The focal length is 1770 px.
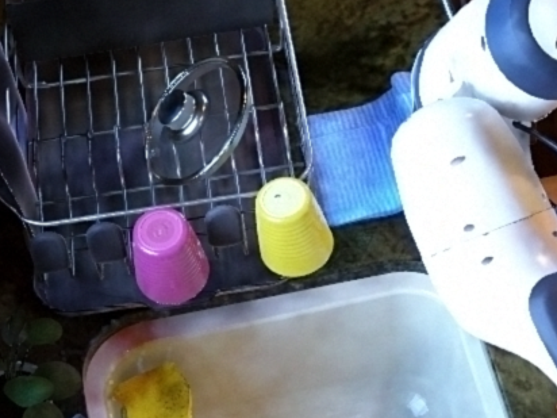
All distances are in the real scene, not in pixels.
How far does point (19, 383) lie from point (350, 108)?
0.551 m

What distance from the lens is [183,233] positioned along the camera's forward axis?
175.2 centimetres

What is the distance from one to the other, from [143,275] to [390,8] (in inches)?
21.03

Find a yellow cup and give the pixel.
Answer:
(283, 250)

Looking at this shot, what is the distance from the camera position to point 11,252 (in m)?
1.938

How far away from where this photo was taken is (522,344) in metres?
1.352

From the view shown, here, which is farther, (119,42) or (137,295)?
(119,42)

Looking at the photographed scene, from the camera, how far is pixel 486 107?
1408 millimetres

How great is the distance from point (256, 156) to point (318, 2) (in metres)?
0.261

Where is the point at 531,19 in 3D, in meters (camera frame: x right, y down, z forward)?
(0.193, -0.145, 1.362)

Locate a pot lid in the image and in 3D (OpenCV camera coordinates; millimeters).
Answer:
(195,133), at (-88, -80, 1880)

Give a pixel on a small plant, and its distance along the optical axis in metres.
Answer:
[33,391], 1.666 metres

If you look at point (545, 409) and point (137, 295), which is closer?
point (545, 409)

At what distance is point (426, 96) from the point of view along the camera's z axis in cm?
148.3

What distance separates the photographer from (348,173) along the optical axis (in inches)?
77.27

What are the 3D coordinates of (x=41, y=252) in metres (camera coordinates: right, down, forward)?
(-0.240, 0.044, 1.787)

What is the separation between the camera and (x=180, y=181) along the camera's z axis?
1879mm

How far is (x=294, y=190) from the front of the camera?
1774 mm

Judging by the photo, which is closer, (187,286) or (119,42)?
(187,286)

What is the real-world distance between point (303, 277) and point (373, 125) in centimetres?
22.1
